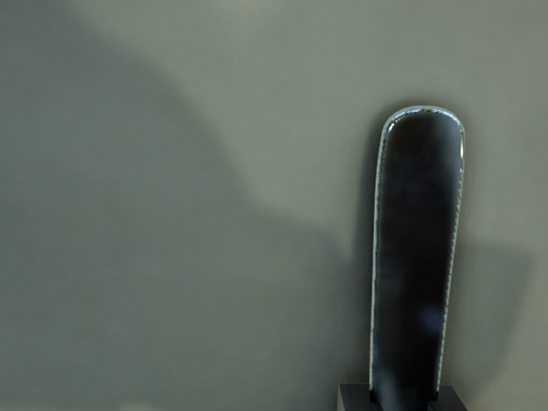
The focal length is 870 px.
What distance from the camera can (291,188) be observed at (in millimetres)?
153

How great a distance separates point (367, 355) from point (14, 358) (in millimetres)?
68

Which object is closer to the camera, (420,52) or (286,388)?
(420,52)

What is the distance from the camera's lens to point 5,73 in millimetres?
144

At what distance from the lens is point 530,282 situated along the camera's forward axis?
6.35 inches

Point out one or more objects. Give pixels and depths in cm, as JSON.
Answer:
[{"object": "fork", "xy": [401, 244], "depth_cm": 15.1}]

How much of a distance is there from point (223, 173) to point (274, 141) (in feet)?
0.035

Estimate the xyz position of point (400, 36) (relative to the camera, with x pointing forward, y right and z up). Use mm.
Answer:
(143, 20, 27)

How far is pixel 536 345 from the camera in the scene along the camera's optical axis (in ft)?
0.547

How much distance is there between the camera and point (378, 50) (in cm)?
14.4

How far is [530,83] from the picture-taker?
0.481ft

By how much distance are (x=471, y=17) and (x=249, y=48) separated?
3.6 cm

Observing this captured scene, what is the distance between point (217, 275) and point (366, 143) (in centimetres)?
3.6

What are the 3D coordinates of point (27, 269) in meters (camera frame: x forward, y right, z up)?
(0.159, -0.045, -0.012)

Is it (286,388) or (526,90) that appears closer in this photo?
(526,90)

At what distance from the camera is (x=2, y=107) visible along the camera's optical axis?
14.7 cm

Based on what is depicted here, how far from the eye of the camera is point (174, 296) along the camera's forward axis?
0.161 m
